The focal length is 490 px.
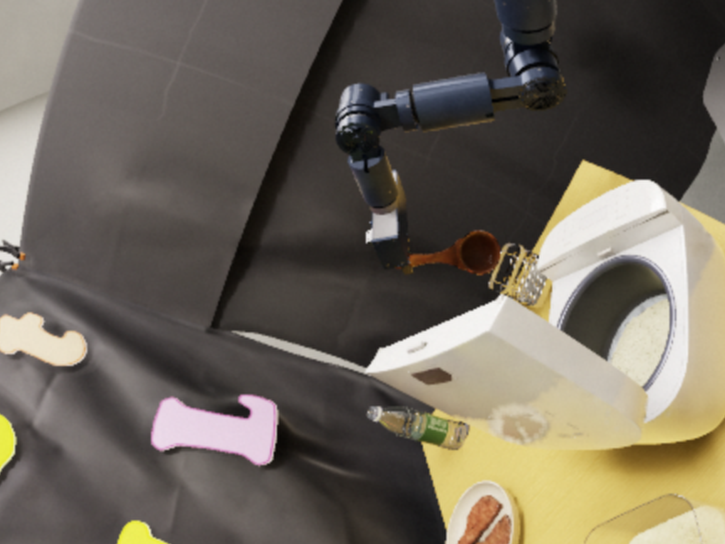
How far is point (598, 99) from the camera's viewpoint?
4.386 feet

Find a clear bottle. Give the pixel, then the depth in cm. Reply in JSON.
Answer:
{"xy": [391, 418], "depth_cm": 97.3}

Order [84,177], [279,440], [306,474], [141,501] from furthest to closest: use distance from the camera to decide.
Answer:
[84,177]
[279,440]
[306,474]
[141,501]

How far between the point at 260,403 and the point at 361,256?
547mm

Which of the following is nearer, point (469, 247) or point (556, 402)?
point (556, 402)

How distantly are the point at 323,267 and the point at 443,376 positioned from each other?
108.9 centimetres

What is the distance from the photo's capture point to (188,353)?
1.368m

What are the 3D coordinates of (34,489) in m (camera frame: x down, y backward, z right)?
(0.412, -0.739, -0.657)

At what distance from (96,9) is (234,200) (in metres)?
0.700

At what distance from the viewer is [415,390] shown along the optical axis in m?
0.503

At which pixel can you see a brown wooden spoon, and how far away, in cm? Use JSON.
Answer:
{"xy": [470, 251], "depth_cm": 94.5}

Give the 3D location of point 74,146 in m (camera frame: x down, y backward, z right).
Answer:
(-0.380, -1.212, -0.830)

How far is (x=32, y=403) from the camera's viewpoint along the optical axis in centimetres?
93.1

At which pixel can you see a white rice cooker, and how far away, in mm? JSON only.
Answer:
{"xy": [551, 395], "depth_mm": 372}

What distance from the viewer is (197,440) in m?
1.036

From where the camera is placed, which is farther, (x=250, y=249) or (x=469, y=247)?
(x=250, y=249)

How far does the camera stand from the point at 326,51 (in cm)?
123.8

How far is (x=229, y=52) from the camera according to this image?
1.174 meters

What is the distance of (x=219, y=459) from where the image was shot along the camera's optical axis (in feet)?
3.379

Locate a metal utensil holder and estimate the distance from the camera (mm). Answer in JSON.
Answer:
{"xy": [539, 284], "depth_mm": 921}

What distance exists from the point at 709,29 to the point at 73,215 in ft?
7.116
